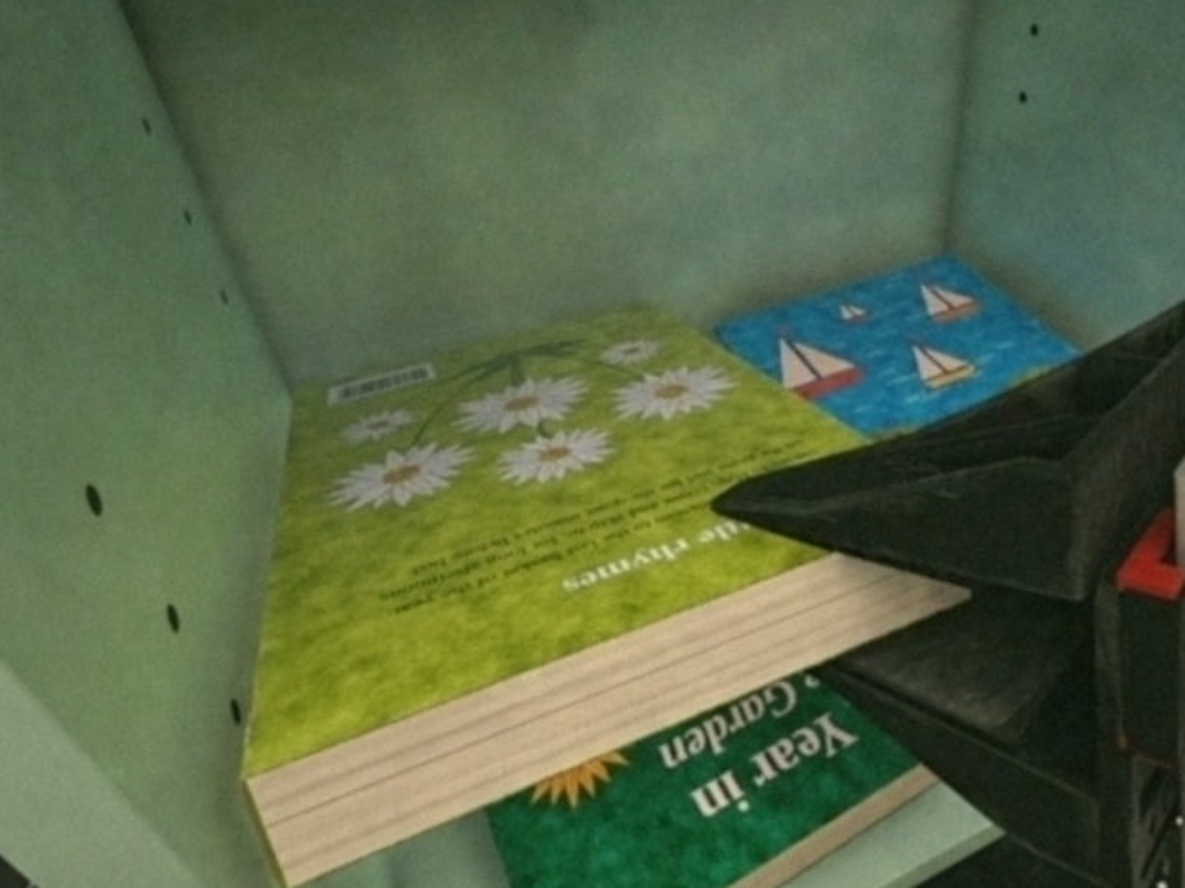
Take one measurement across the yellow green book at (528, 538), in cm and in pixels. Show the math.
True size ≈ 13.0 cm
Endpoints: (257, 655), (824, 412)
Apparent size = √((824 − 257)² + (655 − 412)²) = 617 px
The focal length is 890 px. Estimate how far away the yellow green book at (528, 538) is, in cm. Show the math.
Distance = focal length × true size ÷ apparent size = 890 × 13.0 ÷ 617 = 18.8 cm
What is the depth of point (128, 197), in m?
0.21
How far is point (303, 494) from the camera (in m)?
0.22
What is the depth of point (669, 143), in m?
0.37
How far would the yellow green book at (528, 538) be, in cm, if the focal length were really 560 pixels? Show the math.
Distance = focal length × true size ÷ apparent size = 560 × 13.0 ÷ 617 = 11.8 cm
